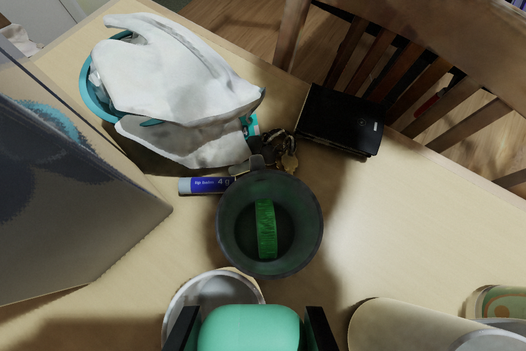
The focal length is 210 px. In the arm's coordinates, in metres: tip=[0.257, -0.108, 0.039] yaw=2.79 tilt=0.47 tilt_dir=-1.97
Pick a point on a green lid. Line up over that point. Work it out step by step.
Green lid: pixel (263, 244)
Where the gripper would land: (252, 317)
Offset right in the picture ≈ 0.009 m
Offset up in the picture ≈ 0.035 m
Picture right, in the arm's axes = (cos(yaw), sin(yaw)) = (cos(2.79), sin(2.79)) = (-0.939, 0.344)
Picture up, in the arm's axes = (-sin(yaw), cos(yaw)) = (-0.344, -0.939)
Move = offset right · picture right + offset up · picture up = 0.009 · (-0.939, 0.344) + 0.035 · (-0.344, -0.939) = (-0.020, -0.030) m
Goal = tip + move = (0.257, -0.108) + (-0.020, -0.030) = (0.237, -0.138) m
Length of the move = √((-0.020)² + (-0.030)²) = 0.036 m
Lined up before the move (within 0.02 m)? 0.036 ≥ 0.02, so no
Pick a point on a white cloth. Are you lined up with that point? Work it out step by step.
White cloth: pixel (158, 69)
Where the gripper would land: (252, 317)
Offset right in the picture ≈ -0.084 m
Offset up in the picture ≈ 0.178 m
Picture right, in the arm's axes = (cos(yaw), sin(yaw)) = (cos(2.79), sin(2.79)) = (-0.939, 0.344)
Picture up, in the arm's axes = (-sin(yaw), cos(yaw)) = (-0.344, -0.939)
Move = offset right · picture right + offset up · picture up = -0.084 · (-0.939, 0.344) + 0.178 · (-0.344, -0.939) = (0.018, -0.196) m
Goal = tip + move = (0.257, -0.108) + (0.018, -0.196) = (0.275, -0.304) m
Length of the move = √(0.018² + (-0.196)²) = 0.197 m
Lined up (within 0.02 m)? 0.197 ≥ 0.02, so no
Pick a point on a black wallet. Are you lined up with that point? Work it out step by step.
Black wallet: pixel (336, 119)
Where the gripper would land: (252, 317)
Offset right in the picture ≈ 0.108 m
Offset up in the picture ≈ 0.194 m
Picture right, in the arm's axes = (cos(yaw), sin(yaw)) = (cos(2.79), sin(2.79)) = (-0.939, 0.344)
Picture up, in the arm's axes = (-sin(yaw), cos(yaw)) = (-0.344, -0.939)
Move = offset right · picture right + offset up · picture up = 0.108 · (-0.939, 0.344) + 0.194 · (-0.344, -0.939) = (-0.168, -0.145) m
Goal = tip + move = (0.257, -0.108) + (-0.168, -0.145) = (0.089, -0.253) m
Length of the move = √((-0.168)² + (-0.145)²) = 0.222 m
Lined up (within 0.02 m)? 0.222 ≥ 0.02, so no
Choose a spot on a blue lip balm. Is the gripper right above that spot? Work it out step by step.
Blue lip balm: pixel (215, 183)
Where the gripper would land: (252, 317)
Offset right in the picture ≈ -0.046 m
Offset up in the picture ≈ 0.106 m
Picture right, in the arm's axes = (cos(yaw), sin(yaw)) = (cos(2.79), sin(2.79)) = (-0.939, 0.344)
Picture up, in the arm's axes = (-sin(yaw), cos(yaw)) = (-0.344, -0.939)
Move = offset right · picture right + offset up · picture up = -0.046 · (-0.939, 0.344) + 0.106 · (-0.344, -0.939) = (0.007, -0.115) m
Goal = tip + move = (0.257, -0.108) + (0.007, -0.115) = (0.264, -0.223) m
Length of the move = √(0.007² + (-0.115)²) = 0.115 m
Lined up (within 0.02 m)? 0.115 ≥ 0.02, so no
